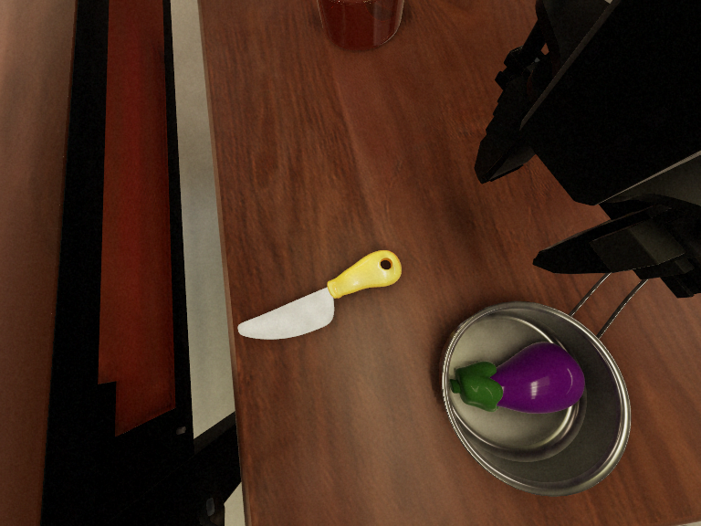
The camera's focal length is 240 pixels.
The image puts the knife @ (308, 312) at a depth of 173 millimeters.
The silver pot @ (523, 461) and the purple toy eggplant @ (486, 383) are 51 millimeters apart.
Of the point at (343, 377) and the purple toy eggplant @ (486, 383), the camera is closer to the purple toy eggplant @ (486, 383).
A string stretched from the point at (497, 222) to the knife @ (308, 312) would measure 160 millimeters.
